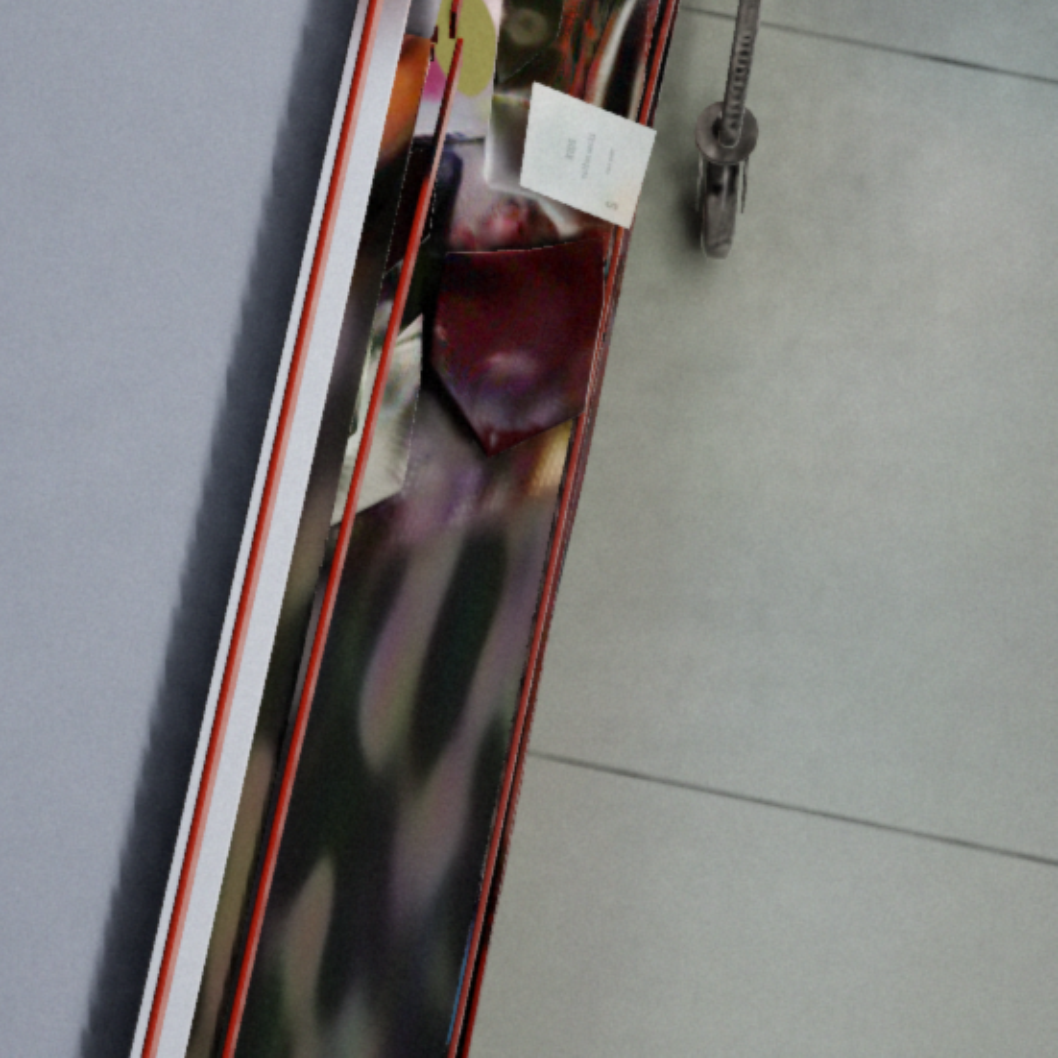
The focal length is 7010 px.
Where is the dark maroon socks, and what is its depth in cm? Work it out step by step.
Position in the image: (511, 315)
Endpoints: (510, 251), (529, 439)
Size in the image = sqrt((529 - 510)^2 + (439 - 251)^2) = 189 px
Actual size: about 12.2 cm
Depth = focal length * actual size / size in the image = 7010 * 12.2 / 189 = 452.5 cm
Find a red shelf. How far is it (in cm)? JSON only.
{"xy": [252, 941], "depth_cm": 410.5}
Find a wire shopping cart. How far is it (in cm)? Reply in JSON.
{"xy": [732, 127], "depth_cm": 518.7}
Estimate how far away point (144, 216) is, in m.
3.478
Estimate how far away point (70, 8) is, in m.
3.508
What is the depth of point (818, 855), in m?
5.225
